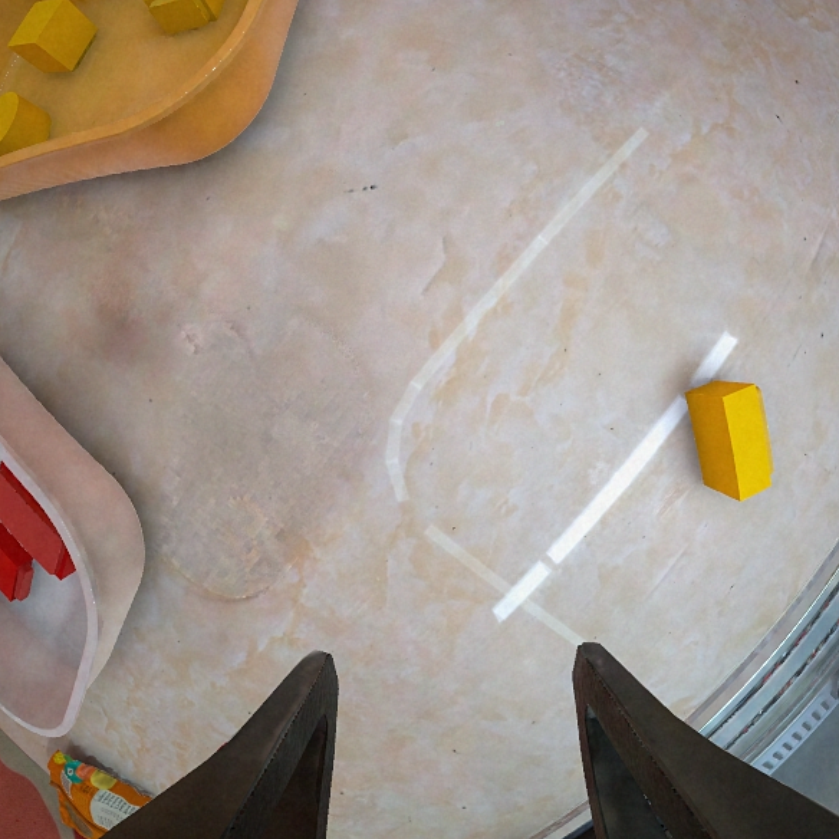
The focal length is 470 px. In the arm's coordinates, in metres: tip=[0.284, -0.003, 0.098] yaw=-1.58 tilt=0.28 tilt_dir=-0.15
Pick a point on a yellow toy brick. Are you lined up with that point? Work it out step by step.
Yellow toy brick: pixel (743, 440)
Spot straight below the gripper: (440, 516)
Gap right in the image: about 0.127 m
Gap up in the image: about 0.034 m
Image right, in the arm's axes = (cos(yaw), sin(yaw)) = (cos(-1.58), sin(-1.58)) = (-0.009, -1.000)
Image up, in the arm's axes = (-sin(yaw), cos(yaw)) = (1.000, -0.009)
Move = gap right * image right + gap up * image up = 0.127 * (-0.009, -1.000) + 0.034 * (1.000, -0.009) = (0.033, -0.127) m
Goal = tip + move = (0.284, -0.003) + (0.033, -0.127) = (0.317, -0.130) m
Length of the move = sqrt(0.033^2 + (-0.127)^2) = 0.131 m
Lined up (within 0.02 m)? 0.131 >= 0.02, so no
